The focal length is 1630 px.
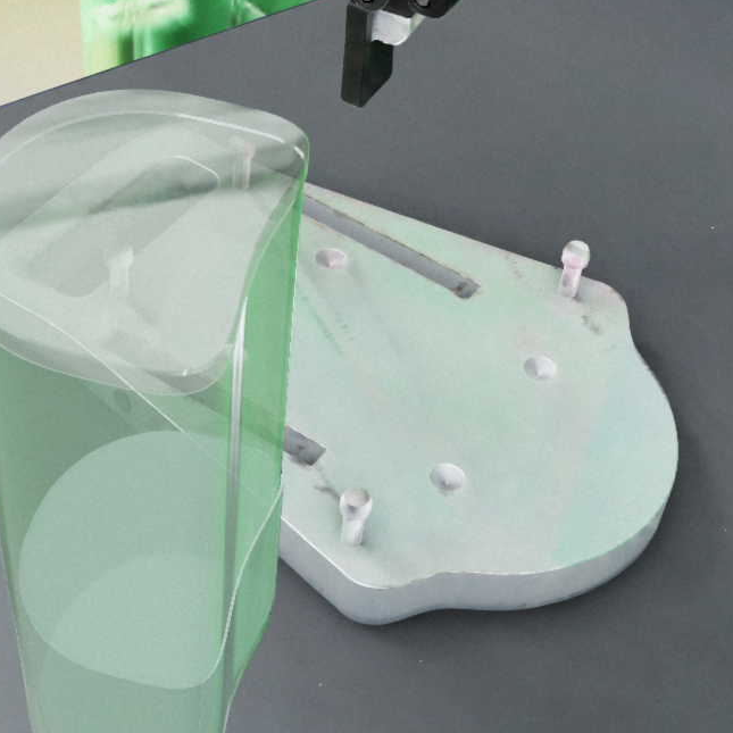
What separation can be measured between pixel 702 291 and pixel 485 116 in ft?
0.47

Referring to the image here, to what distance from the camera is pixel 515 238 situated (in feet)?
2.38

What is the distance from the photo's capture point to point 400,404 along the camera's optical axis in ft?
2.04

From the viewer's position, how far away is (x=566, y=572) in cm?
57.7

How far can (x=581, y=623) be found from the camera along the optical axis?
586mm

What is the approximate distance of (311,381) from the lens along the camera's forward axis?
62.5 centimetres

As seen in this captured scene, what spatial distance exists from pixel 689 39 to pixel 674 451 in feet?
1.00

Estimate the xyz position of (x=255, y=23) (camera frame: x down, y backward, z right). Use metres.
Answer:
(-0.170, -0.818, -0.055)

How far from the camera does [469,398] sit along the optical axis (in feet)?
2.05

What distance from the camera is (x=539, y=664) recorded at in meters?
0.57

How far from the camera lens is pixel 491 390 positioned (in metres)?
0.63

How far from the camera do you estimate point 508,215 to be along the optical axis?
73.6 centimetres

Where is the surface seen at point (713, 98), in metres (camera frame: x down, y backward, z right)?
(-0.132, -0.811, 0.171)

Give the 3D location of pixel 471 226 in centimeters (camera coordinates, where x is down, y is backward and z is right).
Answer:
(-6.2, -72.9, 4.7)
